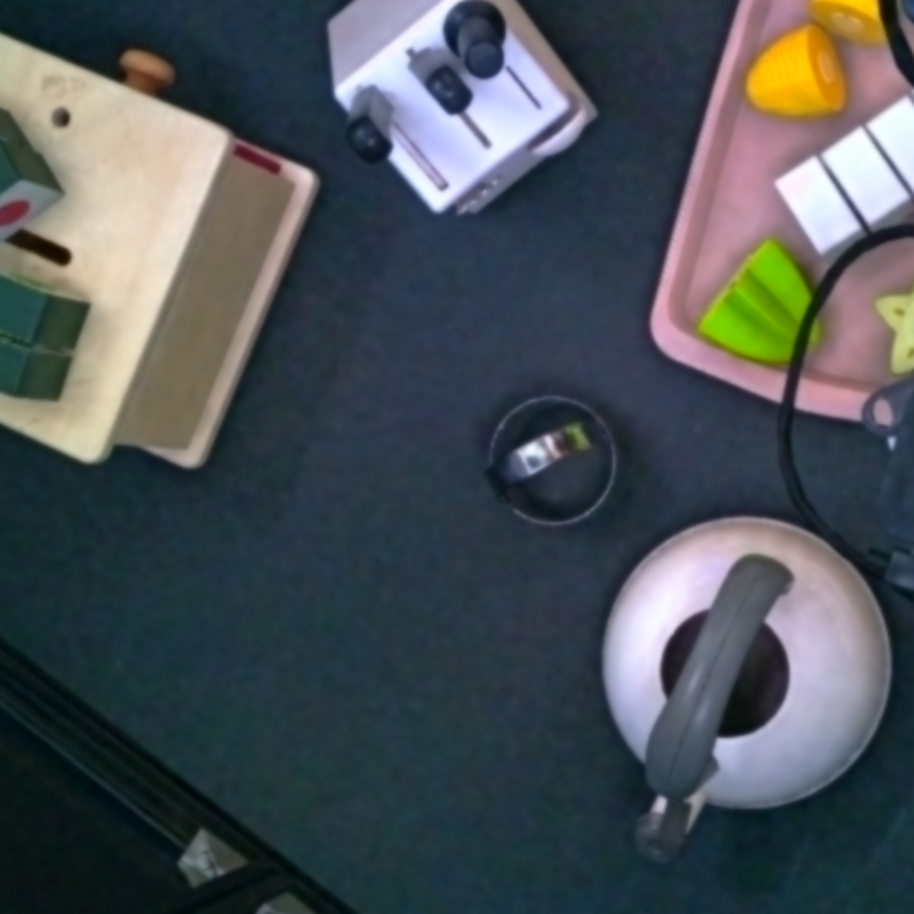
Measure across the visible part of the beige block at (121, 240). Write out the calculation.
Physical size ≈ 18.5 cm
Edge pixels: (83, 461), (154, 55)
Size in the image = √((154 - 83)² + (461 - 55)²) = 412 px
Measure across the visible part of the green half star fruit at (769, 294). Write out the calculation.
Physical size ≈ 4.5 cm
Edge pixels: (737, 352), (789, 261)
Size in the image = √((789 - 737)² + (352 - 261)²) = 105 px
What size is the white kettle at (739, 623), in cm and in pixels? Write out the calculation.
Physical size ≈ 12.2 cm
Edge pixels: (720, 519), (773, 806)
Size in the image = √((773 - 720)² + (806 - 519)²) = 292 px
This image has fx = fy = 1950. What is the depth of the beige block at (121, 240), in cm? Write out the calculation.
Depth = focal length · physical size / size in the image = 1950 · 18.5 / 412 = 87.6 cm
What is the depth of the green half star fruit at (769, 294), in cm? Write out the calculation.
Depth = focal length · physical size / size in the image = 1950 · 4.5 / 105 = 83.6 cm
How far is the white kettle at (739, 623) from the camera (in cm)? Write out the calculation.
Depth = focal length · physical size / size in the image = 1950 · 12.2 / 292 = 81.5 cm
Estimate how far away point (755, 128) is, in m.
0.860
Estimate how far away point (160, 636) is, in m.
0.911
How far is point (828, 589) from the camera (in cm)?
80.0
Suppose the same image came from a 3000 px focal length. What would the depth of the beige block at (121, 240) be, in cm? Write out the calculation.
Depth = focal length · physical size / size in the image = 3000 · 18.5 / 412 = 134.7 cm
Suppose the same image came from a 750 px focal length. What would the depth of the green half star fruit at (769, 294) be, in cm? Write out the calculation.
Depth = focal length · physical size / size in the image = 750 · 4.5 / 105 = 32.1 cm
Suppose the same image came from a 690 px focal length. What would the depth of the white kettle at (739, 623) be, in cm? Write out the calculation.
Depth = focal length · physical size / size in the image = 690 · 12.2 / 292 = 28.8 cm
